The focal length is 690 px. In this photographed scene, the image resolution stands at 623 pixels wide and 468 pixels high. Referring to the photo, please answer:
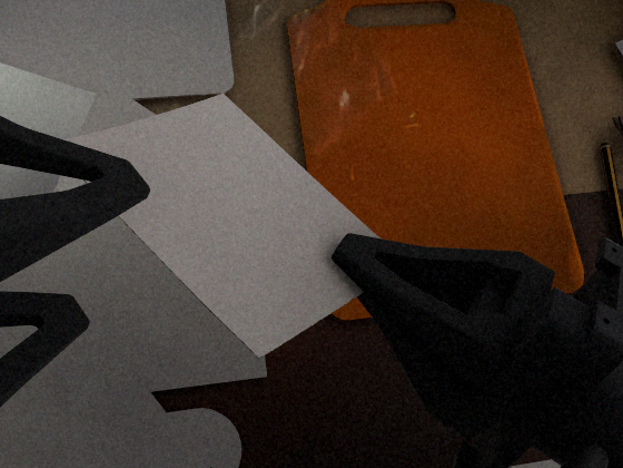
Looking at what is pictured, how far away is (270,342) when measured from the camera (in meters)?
0.24

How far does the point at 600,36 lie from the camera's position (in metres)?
0.51

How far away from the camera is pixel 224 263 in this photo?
259 millimetres

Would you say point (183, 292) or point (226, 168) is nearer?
point (226, 168)

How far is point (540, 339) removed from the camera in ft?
0.75

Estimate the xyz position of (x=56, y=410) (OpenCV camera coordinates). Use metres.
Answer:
(-0.145, 0.100, 0.395)

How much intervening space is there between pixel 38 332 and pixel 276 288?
0.273 ft

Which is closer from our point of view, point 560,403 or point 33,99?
point 560,403

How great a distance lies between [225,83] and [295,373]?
7.76 inches

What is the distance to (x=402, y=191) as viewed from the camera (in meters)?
0.46

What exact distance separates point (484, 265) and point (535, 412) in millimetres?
64

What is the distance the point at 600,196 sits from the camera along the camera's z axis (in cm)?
47.3

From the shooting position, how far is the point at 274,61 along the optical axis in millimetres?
479

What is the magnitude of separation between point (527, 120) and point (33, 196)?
1.274 ft

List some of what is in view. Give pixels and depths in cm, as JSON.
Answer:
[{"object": "white card", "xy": [274, 212], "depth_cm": 29.1}]

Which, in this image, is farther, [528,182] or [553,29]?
[553,29]

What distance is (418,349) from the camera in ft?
0.87

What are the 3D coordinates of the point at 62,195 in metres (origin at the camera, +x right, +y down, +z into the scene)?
(-0.064, -0.010, 0.178)
